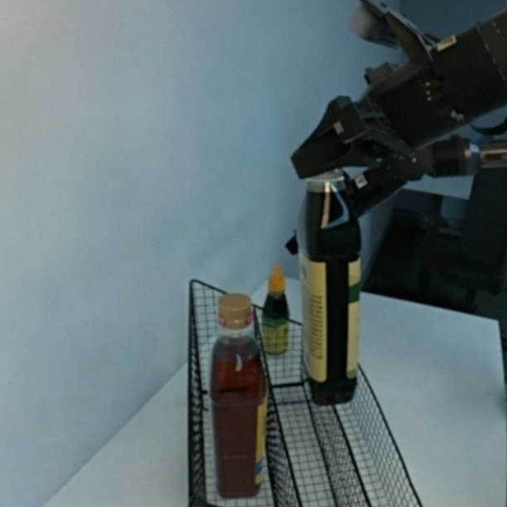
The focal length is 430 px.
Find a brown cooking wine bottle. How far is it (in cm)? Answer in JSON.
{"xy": [237, 395], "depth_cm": 40.0}
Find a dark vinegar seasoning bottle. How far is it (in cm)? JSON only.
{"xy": [326, 204], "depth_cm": 32.7}
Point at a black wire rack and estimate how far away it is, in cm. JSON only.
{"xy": [195, 504], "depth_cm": 27.3}
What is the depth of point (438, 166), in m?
0.52
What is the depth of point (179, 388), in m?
0.75
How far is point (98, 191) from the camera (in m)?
0.52
